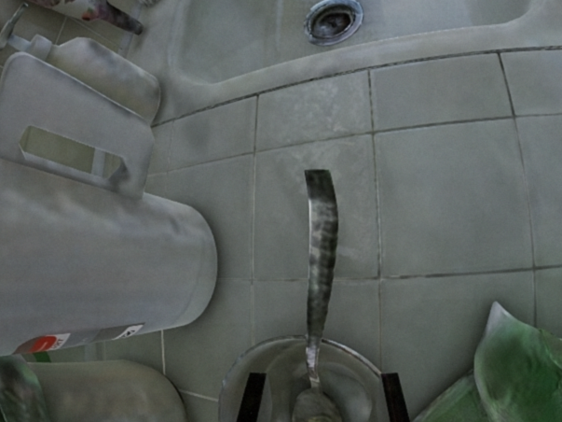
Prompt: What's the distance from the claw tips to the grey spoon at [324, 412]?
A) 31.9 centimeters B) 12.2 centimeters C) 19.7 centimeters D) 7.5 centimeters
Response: B

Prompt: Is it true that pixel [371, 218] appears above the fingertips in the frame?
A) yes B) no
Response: A

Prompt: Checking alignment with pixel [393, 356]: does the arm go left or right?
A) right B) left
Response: A

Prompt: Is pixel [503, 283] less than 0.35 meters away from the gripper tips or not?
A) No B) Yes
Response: B

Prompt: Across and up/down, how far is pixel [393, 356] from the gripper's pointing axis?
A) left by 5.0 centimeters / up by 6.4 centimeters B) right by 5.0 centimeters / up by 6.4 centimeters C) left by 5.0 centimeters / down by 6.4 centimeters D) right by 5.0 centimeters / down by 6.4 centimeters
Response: D

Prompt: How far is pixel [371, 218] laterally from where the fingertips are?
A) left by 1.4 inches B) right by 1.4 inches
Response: B

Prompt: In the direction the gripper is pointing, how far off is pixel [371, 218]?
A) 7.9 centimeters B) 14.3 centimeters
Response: B

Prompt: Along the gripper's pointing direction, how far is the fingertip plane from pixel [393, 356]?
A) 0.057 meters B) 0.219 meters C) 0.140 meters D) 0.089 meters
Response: D

